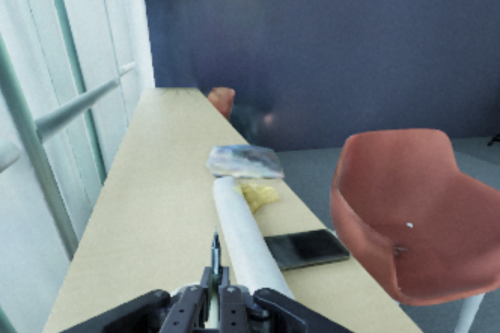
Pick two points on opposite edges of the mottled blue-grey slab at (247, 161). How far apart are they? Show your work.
True size ≈ 22.3 cm
Opposite edges: (206, 161), (279, 161)
Size in the image = 279 − 206 = 73 px
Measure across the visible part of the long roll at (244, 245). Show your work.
True size ≈ 6.1 cm
Opposite edges: (229, 253), (263, 236)
Size in the image = √((263 − 229)² + (253 − 236)²) = 38 px
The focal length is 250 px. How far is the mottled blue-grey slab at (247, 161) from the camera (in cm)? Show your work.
Distance from the camera = focal length × true size ÷ size in the image = 250 × 22.3 ÷ 73 = 76.4 cm
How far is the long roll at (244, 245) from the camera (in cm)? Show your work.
Distance from the camera = focal length × true size ÷ size in the image = 250 × 6.1 ÷ 38 = 40.1 cm
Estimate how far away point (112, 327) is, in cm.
11.0
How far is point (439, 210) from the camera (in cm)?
98.0
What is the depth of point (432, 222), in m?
0.98
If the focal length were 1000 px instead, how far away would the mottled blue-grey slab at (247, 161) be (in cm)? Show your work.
Distance from the camera = focal length × true size ÷ size in the image = 1000 × 22.3 ÷ 73 = 305.5 cm
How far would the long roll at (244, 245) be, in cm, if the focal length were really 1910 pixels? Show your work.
Distance from the camera = focal length × true size ÷ size in the image = 1910 × 6.1 ÷ 38 = 306.6 cm
